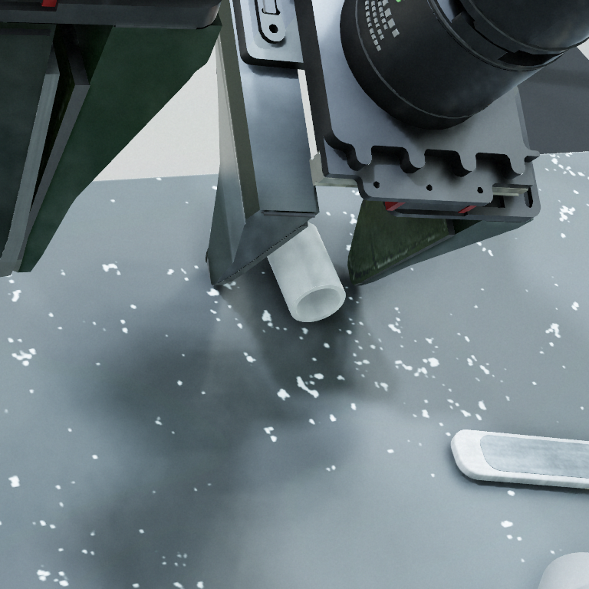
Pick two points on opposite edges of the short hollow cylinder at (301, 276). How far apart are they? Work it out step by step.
Physical size ≈ 2.1 cm
Endpoints: (279, 286), (331, 263)
Size in the image = √((331 − 279)² + (286 − 263)²) = 57 px
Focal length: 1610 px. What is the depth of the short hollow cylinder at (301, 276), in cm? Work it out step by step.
Distance from the camera = focal length × physical size / size in the image = 1610 × 2.1 / 57 = 59.3 cm
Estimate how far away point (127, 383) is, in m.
0.531
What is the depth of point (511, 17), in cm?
45.1
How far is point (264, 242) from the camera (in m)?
0.535
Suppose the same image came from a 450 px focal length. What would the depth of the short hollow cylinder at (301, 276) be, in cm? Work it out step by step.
Distance from the camera = focal length × physical size / size in the image = 450 × 2.1 / 57 = 16.6 cm
